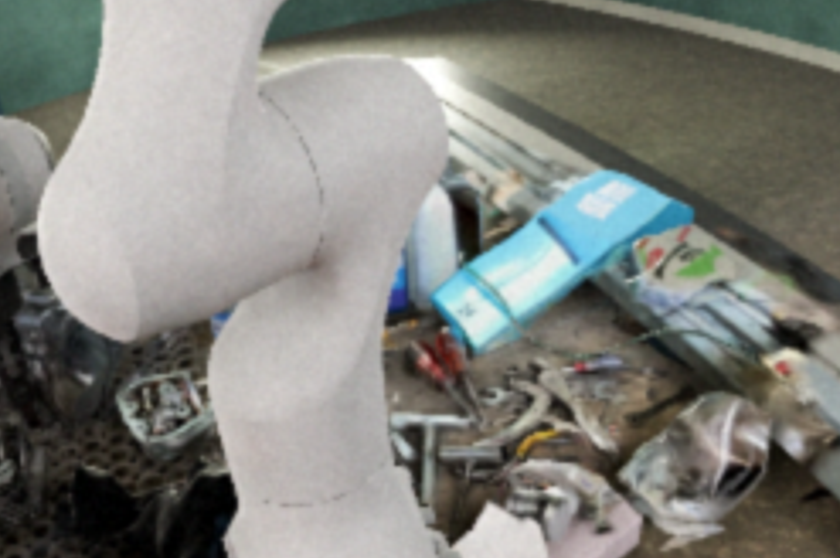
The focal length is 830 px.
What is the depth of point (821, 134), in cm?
187.3
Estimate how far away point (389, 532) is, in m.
0.536
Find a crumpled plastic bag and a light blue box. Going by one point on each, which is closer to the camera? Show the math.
Crumpled plastic bag: pixel (709, 450), depth ≈ 84.9 cm
Light blue box: pixel (624, 209), depth ≈ 114.6 cm
Depths: 84.9 < 114.6
Closer to the camera: crumpled plastic bag
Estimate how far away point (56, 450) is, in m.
1.002
